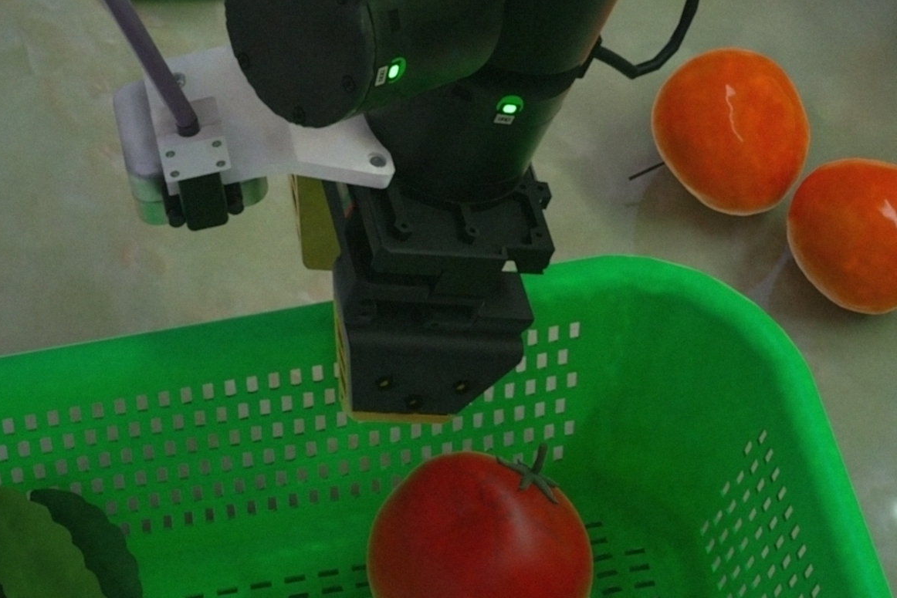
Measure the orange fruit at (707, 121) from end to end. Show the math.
Actual span ≈ 6.0 cm
Opposite edges: (653, 103), (806, 155)
Apparent span = √((806 − 653)² + (155 − 103)²) = 162 px
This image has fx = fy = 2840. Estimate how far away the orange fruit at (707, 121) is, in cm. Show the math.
Depth = focal length × actual span / apparent span = 2840 × 6.0 / 162 = 105.2 cm
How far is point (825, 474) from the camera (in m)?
0.892
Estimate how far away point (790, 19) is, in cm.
113.7
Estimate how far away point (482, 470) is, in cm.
92.2
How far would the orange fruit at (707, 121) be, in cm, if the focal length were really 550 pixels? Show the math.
Depth = focal length × actual span / apparent span = 550 × 6.0 / 162 = 20.4 cm
